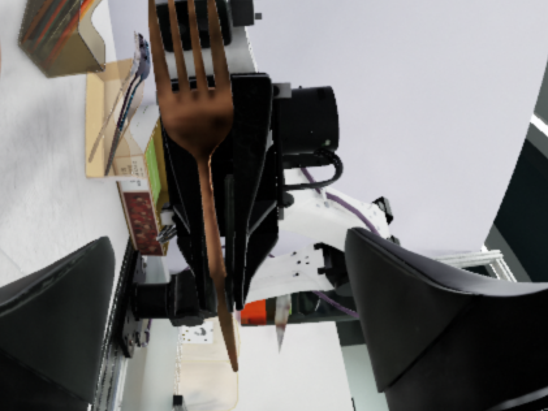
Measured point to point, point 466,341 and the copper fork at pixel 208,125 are 11.0 cm apart.
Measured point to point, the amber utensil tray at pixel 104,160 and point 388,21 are 57.3 cm apart.
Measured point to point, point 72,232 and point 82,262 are 36.1 cm apart.
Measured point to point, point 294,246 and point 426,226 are 36.4 cm apart.
